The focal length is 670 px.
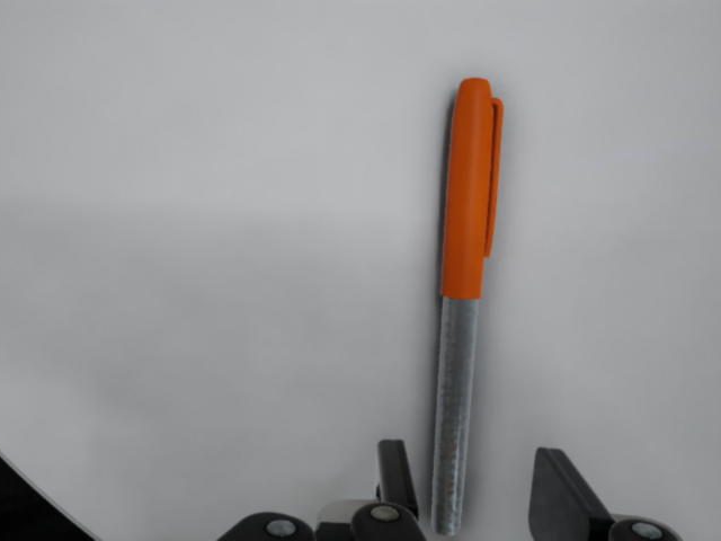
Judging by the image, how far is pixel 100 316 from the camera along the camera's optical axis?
0.209 meters

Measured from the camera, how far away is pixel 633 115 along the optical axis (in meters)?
0.205

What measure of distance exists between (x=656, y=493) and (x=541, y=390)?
50 mm

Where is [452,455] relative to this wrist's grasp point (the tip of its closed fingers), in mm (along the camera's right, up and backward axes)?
(2, -4, -37)

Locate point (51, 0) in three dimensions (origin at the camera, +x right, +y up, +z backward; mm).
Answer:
(-95, 82, -201)

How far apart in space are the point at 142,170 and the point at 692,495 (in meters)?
0.201

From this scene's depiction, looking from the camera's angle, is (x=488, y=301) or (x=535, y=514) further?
(x=488, y=301)

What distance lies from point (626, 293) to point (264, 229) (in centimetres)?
11.5

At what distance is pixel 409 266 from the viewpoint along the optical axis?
0.208 metres

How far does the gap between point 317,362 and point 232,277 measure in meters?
0.038

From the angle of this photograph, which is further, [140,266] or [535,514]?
[140,266]

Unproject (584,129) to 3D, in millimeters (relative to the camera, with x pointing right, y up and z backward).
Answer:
(68, 43, -205)

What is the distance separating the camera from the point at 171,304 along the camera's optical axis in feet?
0.684

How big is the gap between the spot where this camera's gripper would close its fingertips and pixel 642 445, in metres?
0.079

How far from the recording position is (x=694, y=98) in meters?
0.205

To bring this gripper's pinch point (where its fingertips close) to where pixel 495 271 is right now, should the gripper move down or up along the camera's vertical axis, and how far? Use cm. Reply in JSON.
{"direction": "up", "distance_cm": 5.2}

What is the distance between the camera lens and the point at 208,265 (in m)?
0.208

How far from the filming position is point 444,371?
0.202 meters

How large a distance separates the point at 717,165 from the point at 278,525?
0.172 meters

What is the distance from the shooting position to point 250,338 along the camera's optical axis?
0.688 feet

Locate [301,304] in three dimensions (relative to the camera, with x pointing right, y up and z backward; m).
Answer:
(-0.019, -0.011, -0.209)

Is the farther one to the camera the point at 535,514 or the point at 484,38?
the point at 484,38

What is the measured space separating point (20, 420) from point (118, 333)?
43mm

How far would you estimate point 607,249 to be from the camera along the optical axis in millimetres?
208

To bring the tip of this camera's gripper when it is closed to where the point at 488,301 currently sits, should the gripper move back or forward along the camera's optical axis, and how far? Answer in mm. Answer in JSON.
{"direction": "forward", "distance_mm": 44}
